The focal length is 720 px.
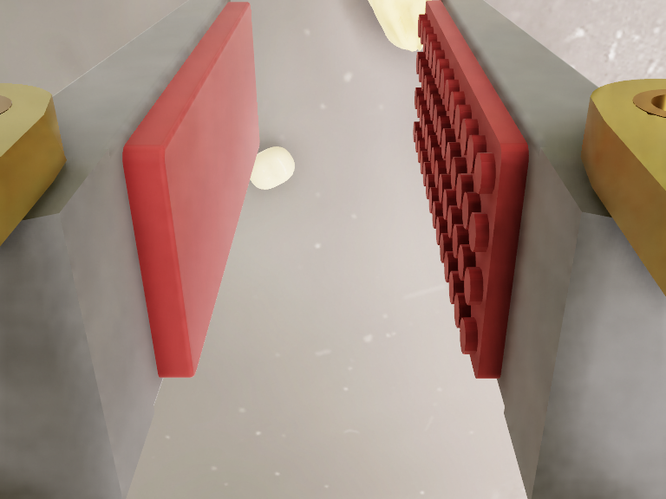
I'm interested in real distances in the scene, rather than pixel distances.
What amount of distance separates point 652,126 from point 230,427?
162mm

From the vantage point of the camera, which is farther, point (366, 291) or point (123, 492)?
point (366, 291)

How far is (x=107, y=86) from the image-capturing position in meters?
0.062

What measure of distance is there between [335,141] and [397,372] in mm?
62

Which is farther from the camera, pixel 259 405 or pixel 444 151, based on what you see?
pixel 259 405

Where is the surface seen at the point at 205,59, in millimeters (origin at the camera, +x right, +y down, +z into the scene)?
(-13, -19, 73)

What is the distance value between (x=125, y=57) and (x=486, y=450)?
151mm

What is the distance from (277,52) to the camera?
5.47 inches

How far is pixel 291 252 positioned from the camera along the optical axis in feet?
0.526

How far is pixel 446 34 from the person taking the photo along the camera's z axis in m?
0.082

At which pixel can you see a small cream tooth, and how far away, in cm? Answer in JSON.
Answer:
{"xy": [274, 165], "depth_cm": 14.4}

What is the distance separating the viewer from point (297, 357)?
0.573 feet

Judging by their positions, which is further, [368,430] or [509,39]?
[368,430]

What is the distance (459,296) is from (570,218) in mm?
24

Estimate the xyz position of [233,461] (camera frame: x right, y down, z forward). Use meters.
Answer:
(-0.026, 0.056, 0.192)

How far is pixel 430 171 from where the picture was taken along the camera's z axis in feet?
0.300

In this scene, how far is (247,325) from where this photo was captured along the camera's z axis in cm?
17.0

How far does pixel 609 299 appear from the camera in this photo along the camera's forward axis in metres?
0.042
